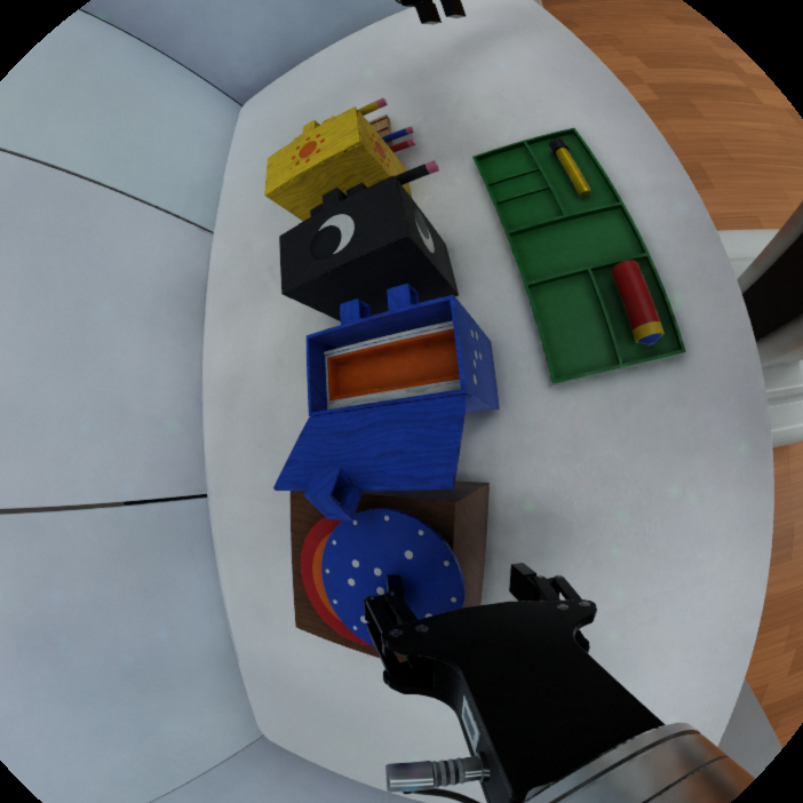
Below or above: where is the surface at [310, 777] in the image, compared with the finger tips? The surface at [310, 777] appears below the finger tips in the image.
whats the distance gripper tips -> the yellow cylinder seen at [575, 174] About 32.1 cm from the yellow cylinder seen at [575, 174].
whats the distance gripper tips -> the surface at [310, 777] About 44.6 cm from the surface at [310, 777].
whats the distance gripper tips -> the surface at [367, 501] About 7.2 cm from the surface at [367, 501].
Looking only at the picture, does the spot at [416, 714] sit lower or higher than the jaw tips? In the picture, the spot at [416, 714] appears lower than the jaw tips.
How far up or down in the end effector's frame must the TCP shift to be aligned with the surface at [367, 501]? For the arm to point straight at the surface at [367, 501], its up/down shift in gripper coordinates is 4.7 cm up.
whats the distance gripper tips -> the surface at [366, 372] About 14.4 cm from the surface at [366, 372].
